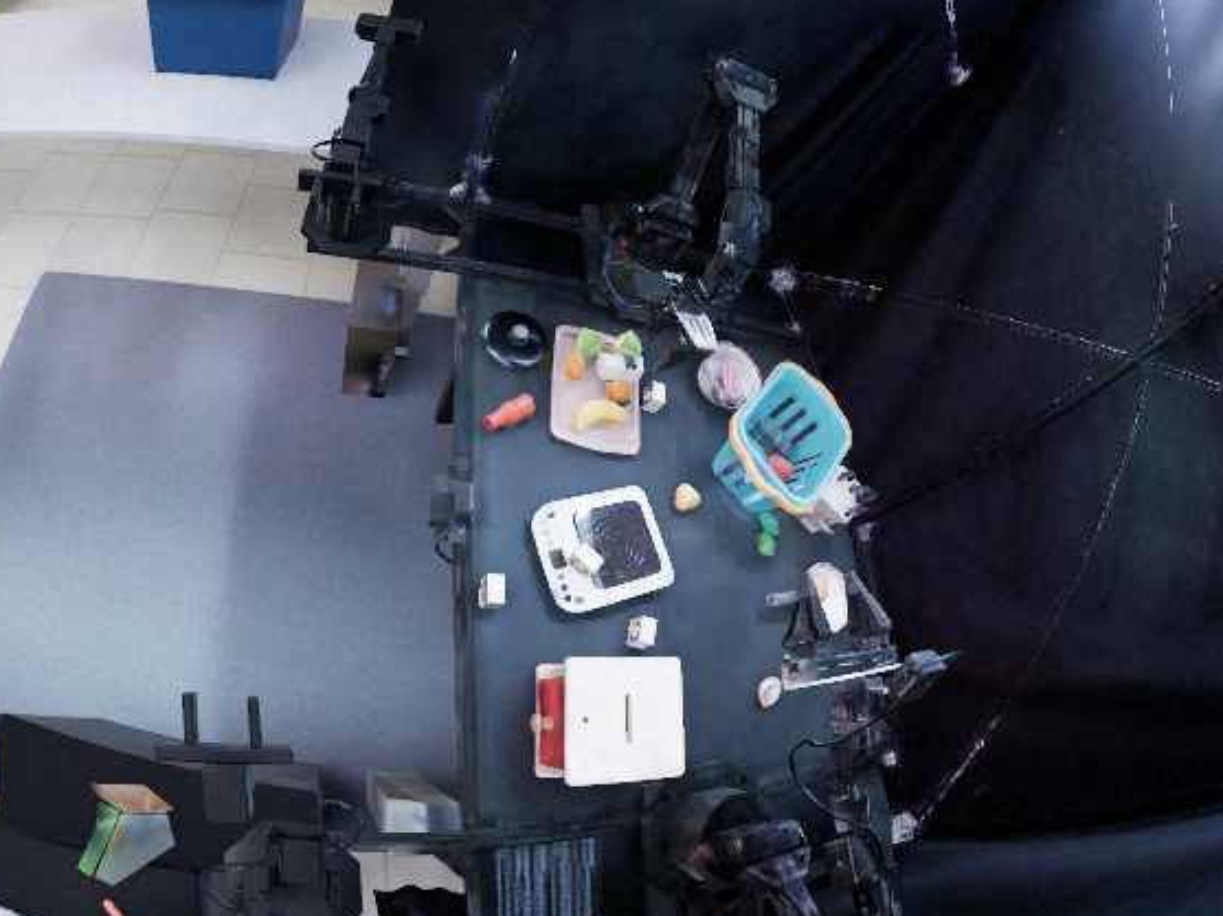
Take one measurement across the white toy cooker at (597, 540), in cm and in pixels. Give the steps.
Real size ≈ 15.3 cm
Edges: (583, 496), (618, 601)
Apparent size = √((618 - 583)² + (601 - 496)²) = 111 px
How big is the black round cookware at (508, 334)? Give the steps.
Real size ≈ 11.5 cm
Edges: (490, 316), (540, 366)
Apparent size = √((540 - 490)² + (366 - 316)²) = 71 px
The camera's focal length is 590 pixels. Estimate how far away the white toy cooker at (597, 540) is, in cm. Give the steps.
Depth = focal length × real size / apparent size = 590 × 15.3 / 111 = 81.3 cm
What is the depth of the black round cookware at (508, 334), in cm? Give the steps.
Depth = focal length × real size / apparent size = 590 × 11.5 / 71 = 95.6 cm
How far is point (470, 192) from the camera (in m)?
1.04
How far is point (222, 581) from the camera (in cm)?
128.0
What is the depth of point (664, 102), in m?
0.98
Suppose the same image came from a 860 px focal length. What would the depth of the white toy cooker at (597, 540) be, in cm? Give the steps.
Depth = focal length × real size / apparent size = 860 × 15.3 / 111 = 118.5 cm
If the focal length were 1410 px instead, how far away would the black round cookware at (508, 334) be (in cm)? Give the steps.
Depth = focal length × real size / apparent size = 1410 × 11.5 / 71 = 228.4 cm
